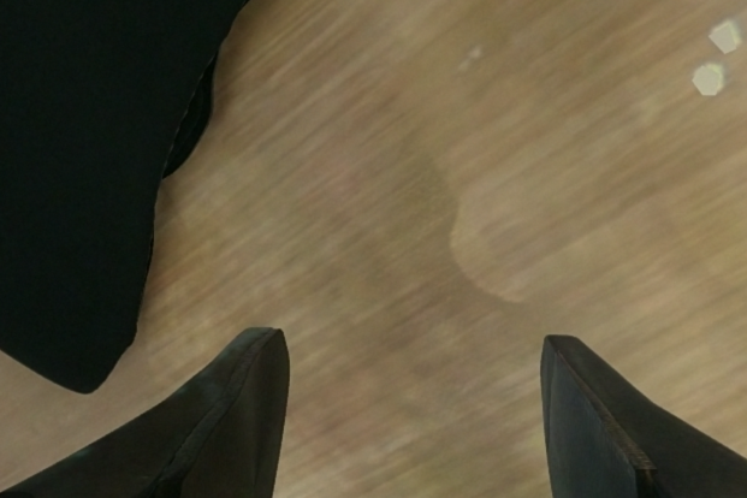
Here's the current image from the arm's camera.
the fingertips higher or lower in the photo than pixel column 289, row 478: higher
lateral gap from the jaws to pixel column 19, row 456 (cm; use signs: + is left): 15.5
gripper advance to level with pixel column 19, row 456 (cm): 5.9
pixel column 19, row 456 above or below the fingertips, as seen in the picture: below
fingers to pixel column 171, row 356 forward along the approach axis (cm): 6.9
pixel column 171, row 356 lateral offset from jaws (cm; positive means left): 8.8
